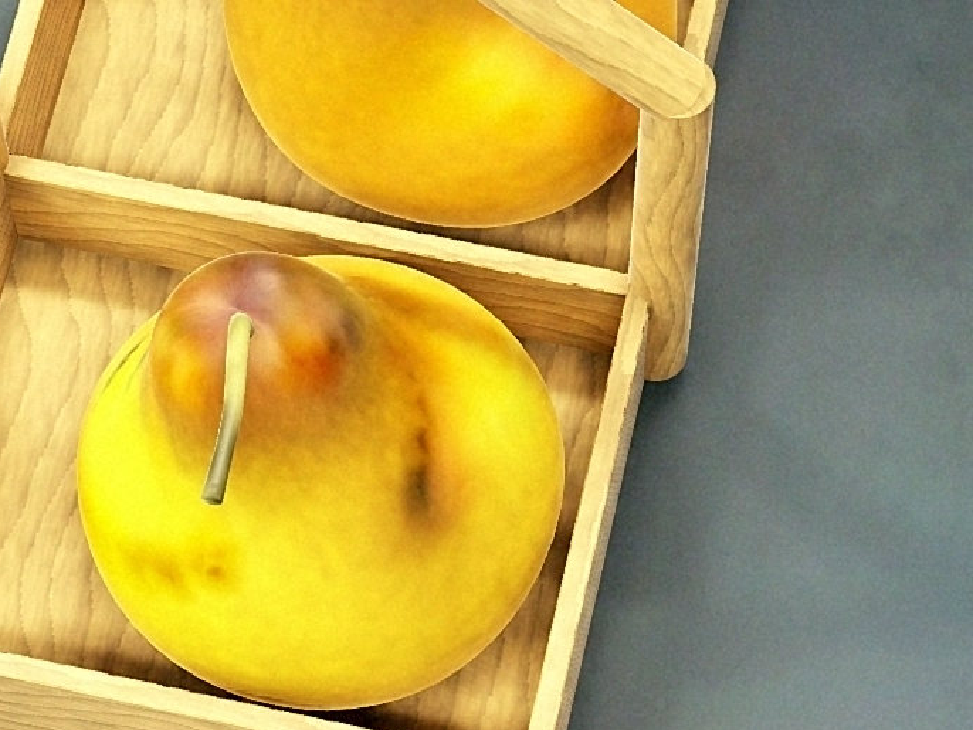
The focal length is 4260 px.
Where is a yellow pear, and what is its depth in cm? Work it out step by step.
Position in the image: (305, 495)
Edges: (82, 421), (552, 539)
Size in pixels = sqrt((552 - 82)^2 + (539 - 421)^2) = 485 px
Actual size: about 7.8 cm
Distance = focal length * actual size / size in pixels = 4260 * 7.8 / 485 = 68.5 cm
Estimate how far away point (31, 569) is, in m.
0.722
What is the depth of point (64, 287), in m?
0.742
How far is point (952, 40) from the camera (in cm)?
75.7
